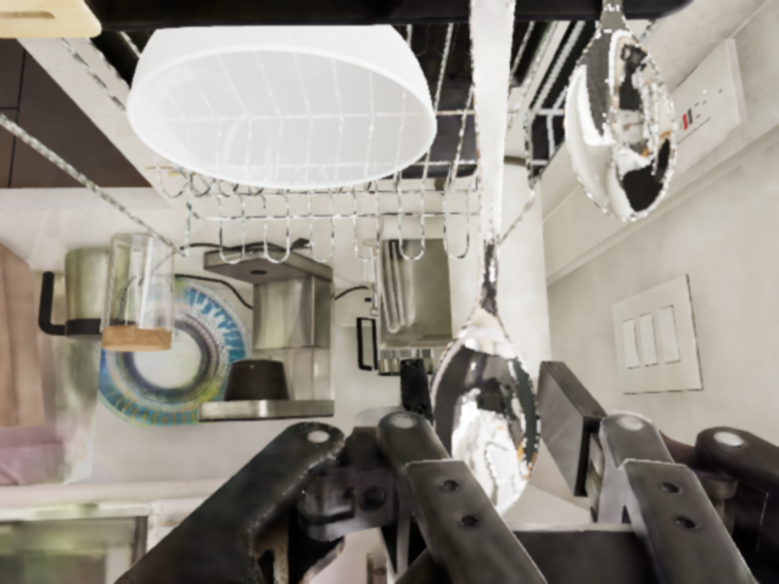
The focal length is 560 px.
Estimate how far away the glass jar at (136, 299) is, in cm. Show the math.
Physical size ≈ 21.0 cm
Edge pixels: (136, 351), (138, 231)
Apparent size = √((138 - 136)² + (351 - 231)²) = 120 px
Depth = focal length · physical size / apparent size = 560 · 21.0 / 120 = 98.0 cm
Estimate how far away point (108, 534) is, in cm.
108.5
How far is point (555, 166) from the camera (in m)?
0.770
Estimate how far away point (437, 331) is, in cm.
97.3
